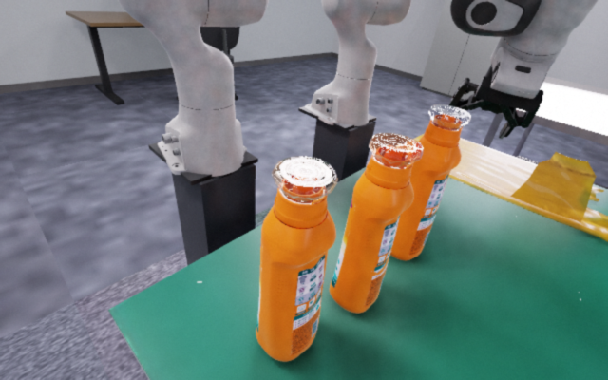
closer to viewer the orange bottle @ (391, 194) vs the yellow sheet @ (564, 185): orange bottle
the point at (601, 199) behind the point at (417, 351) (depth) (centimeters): 42.5
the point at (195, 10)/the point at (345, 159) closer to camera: point at (195, 10)
